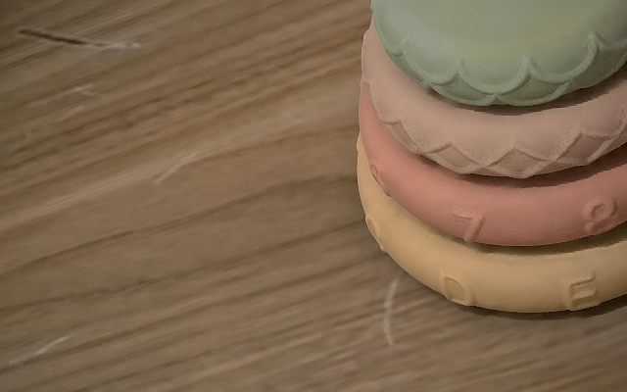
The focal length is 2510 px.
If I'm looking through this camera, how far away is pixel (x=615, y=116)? 544 mm
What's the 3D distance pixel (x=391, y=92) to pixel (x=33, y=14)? 162 mm
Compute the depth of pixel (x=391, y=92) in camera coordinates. 561 mm
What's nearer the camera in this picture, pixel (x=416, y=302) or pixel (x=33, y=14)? pixel (x=416, y=302)
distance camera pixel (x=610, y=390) 558 mm
